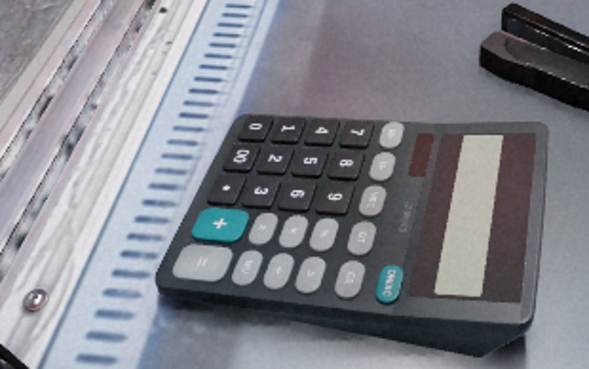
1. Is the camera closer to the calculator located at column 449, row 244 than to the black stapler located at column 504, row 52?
Yes.
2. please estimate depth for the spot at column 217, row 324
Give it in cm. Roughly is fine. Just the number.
33
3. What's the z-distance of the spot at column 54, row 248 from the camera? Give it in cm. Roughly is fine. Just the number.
36
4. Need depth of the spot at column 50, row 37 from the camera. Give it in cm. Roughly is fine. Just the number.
49
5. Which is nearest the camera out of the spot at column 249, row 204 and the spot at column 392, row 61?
spot at column 249, row 204
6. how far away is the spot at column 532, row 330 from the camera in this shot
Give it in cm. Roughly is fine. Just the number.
31
